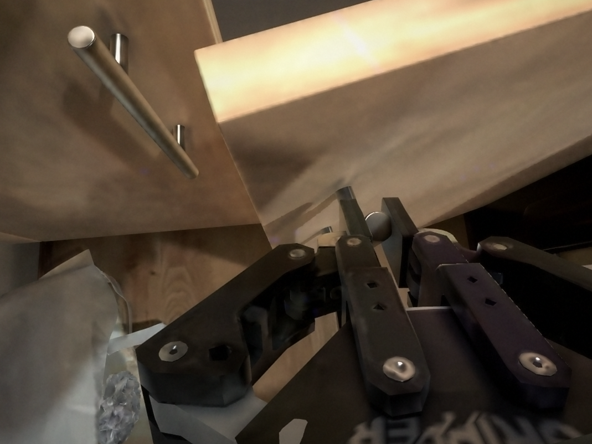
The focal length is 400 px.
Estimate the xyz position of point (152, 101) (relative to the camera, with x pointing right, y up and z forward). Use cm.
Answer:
(-9.7, 8.2, 27.0)

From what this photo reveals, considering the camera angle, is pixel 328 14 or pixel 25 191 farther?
pixel 25 191

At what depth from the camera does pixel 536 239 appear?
58.6 cm

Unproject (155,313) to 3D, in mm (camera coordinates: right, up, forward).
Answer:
(-274, -178, 799)

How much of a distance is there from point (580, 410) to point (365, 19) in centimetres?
9.0

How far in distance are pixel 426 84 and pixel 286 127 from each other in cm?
3.9

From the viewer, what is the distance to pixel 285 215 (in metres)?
0.20

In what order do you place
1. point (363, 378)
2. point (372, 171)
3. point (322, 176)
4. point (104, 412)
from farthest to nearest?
point (104, 412) > point (372, 171) > point (322, 176) > point (363, 378)

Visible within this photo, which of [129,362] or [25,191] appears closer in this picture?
[25,191]

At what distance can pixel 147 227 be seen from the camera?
2.248 feet

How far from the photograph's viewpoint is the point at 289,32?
0.09 meters

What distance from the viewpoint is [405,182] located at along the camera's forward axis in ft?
0.74

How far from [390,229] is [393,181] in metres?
0.07

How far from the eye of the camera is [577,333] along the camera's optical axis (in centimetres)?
11.0

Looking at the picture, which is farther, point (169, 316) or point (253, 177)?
point (169, 316)

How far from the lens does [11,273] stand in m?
0.72

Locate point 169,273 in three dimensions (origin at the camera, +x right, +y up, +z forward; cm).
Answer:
(-25.3, -10.2, 81.3)

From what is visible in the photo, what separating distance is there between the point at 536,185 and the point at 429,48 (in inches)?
23.12

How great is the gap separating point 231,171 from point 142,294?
0.48 m

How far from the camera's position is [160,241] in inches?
32.48

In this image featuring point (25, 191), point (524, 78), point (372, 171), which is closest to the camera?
point (524, 78)

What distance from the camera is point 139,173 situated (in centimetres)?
41.0

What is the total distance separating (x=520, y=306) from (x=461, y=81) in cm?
7.1
